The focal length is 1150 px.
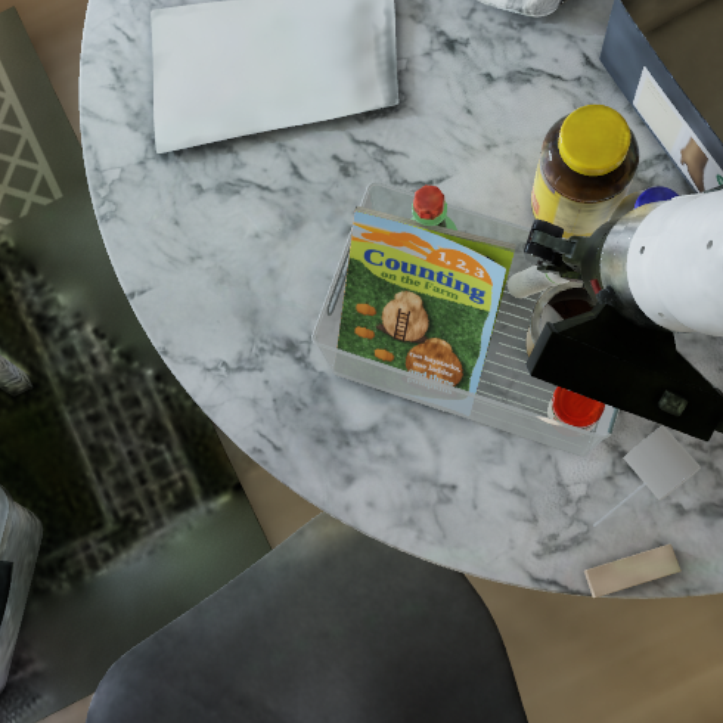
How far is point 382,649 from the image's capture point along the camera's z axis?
4.223 ft

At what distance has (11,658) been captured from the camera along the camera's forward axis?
69.05 inches

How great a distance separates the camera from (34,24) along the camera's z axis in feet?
6.585

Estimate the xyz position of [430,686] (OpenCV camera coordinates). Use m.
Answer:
(0.076, 0.361, 1.279)

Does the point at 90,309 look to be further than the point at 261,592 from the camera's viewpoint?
Yes

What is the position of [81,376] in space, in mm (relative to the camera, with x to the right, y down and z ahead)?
(-452, 25, 1851)

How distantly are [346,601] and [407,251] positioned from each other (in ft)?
1.683

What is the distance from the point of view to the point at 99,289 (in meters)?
1.882

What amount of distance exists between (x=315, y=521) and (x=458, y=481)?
1.113 feet

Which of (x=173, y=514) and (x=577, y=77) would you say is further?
(x=173, y=514)

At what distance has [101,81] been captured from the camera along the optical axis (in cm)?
114.8

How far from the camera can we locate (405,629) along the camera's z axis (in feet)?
4.220

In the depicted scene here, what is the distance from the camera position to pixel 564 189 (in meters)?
0.954

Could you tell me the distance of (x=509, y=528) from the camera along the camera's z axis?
1022mm

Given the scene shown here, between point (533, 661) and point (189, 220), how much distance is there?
937 mm

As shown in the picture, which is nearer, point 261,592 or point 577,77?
point 577,77

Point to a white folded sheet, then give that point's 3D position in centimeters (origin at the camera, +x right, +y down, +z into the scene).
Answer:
[303,40], at (-5.7, -31.4, 112.5)

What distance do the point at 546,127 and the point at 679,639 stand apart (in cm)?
92.0
